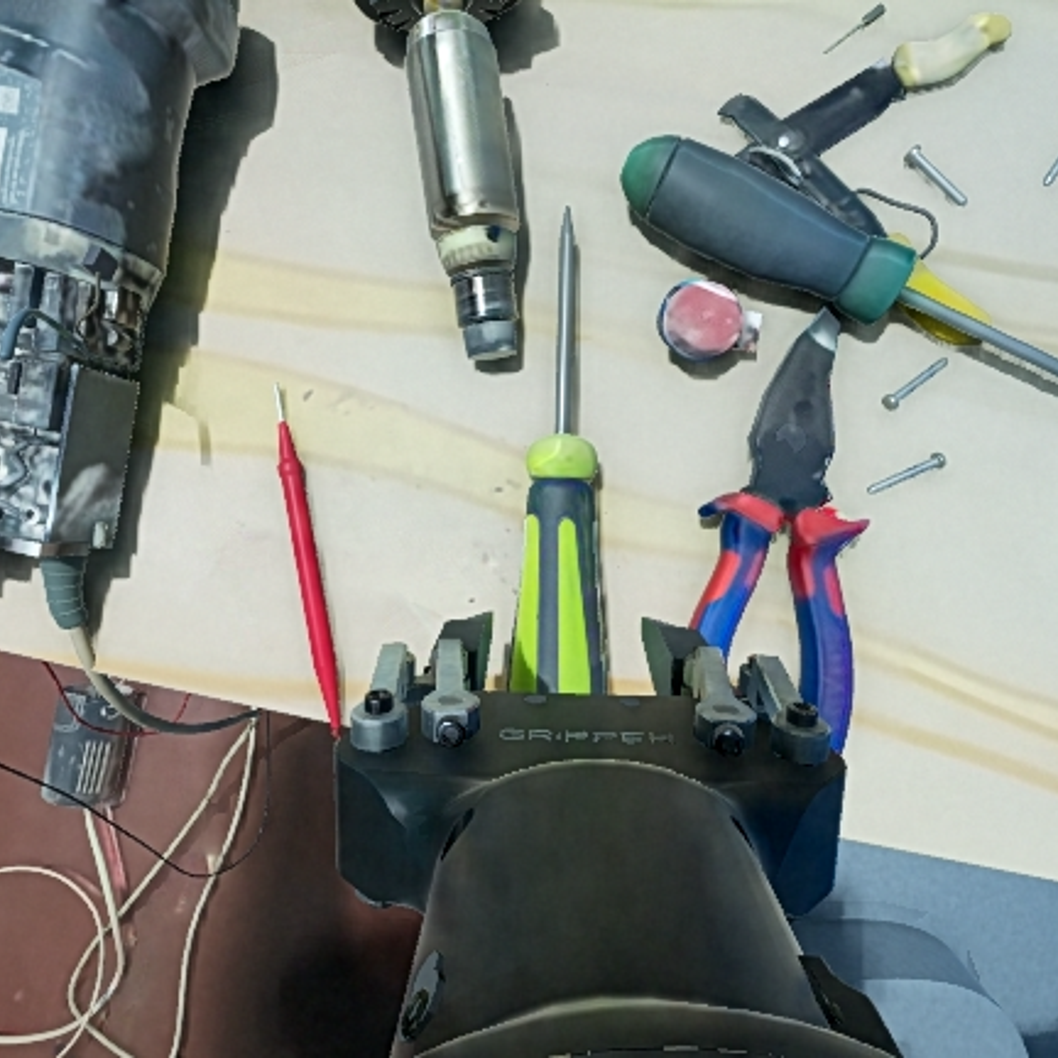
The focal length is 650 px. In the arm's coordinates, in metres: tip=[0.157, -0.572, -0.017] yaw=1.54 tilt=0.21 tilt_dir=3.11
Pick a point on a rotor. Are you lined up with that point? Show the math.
Rotor: pixel (444, 128)
Spot straight below the gripper: (564, 613)
Offset right in the image: about -0.047 m
Offset up in the image: about 0.175 m
Image right, in the arm's axes = (cos(yaw), sin(yaw)) = (cos(1.54), sin(1.54)) = (0.031, 1.000)
Image up, in the arm's axes = (-sin(yaw), cos(yaw)) = (-1.000, 0.031)
Move = offset right * image right + offset up * image up = -0.047 * (0.031, 1.000) + 0.175 * (-1.000, 0.031) = (-0.176, -0.042) m
Goal = tip + move = (0.157, -0.572) + (-0.176, -0.042) = (-0.019, -0.614) m
Distance to move = sqrt((-0.176)^2 + (-0.042)^2) = 0.181 m
Lined up (within 0.02 m)? 0.181 >= 0.02, so no
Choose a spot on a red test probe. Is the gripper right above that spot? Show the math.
Red test probe: pixel (302, 532)
Spot straight below the gripper: (564, 613)
Offset right in the image: about -0.104 m
Offset up in the image: about 0.030 m
Image right, in the arm's axes = (cos(yaw), sin(yaw)) = (cos(1.54), sin(1.54)) = (0.031, 1.000)
Image up, in the arm's axes = (-sin(yaw), cos(yaw)) = (-1.000, 0.031)
Move = offset right * image right + offset up * image up = -0.104 * (0.031, 1.000) + 0.030 * (-1.000, 0.031) = (-0.033, -0.103) m
Goal = tip + move = (0.157, -0.572) + (-0.033, -0.103) = (0.124, -0.675) m
Distance to move = sqrt((-0.033)^2 + (-0.103)^2) = 0.108 m
Lined up (within 0.02 m)? 0.108 >= 0.02, so no
